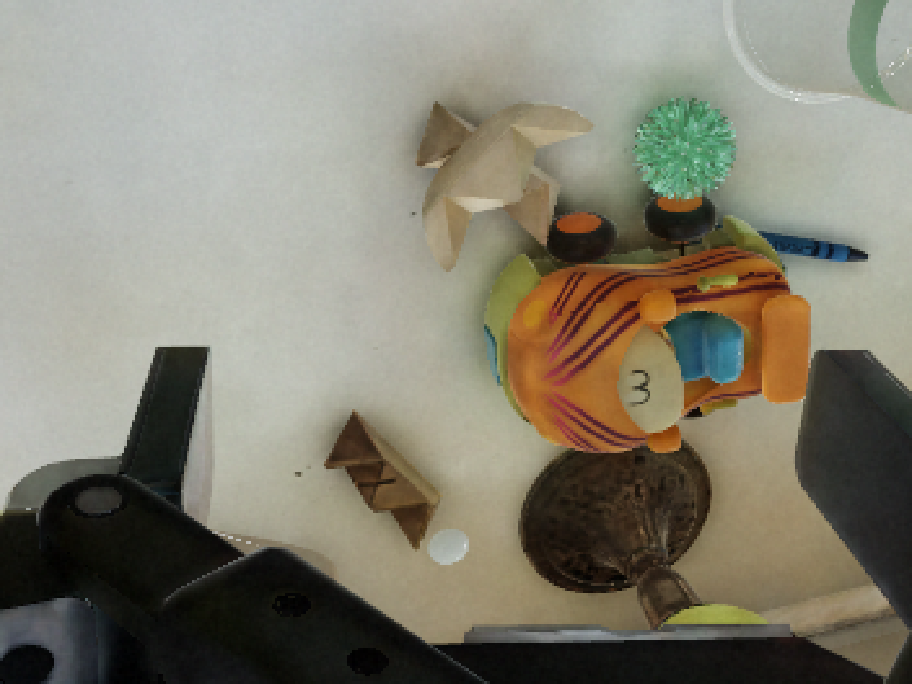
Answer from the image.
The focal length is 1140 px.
Teleop here, how wide is the green pom pom ball at pixel (693, 154) so I can set the jaws?
1: 35 mm 2: 61 mm
-> 1
Checking: how far is the green pom pom ball at pixel (693, 154) from my camera right now?
1: 427 mm 2: 938 mm
-> 1
How far does the orange toy car at pixel (711, 332) sit from the green pom pom ball at pixel (693, 154)?
1: 70 mm 2: 31 mm 3: 47 mm 4: 21 mm
-> 1
Depth reading at the tan faceted toy at pixel (514, 136)?
1: 985 mm 2: 253 mm 3: 626 mm 4: 398 mm
-> 4
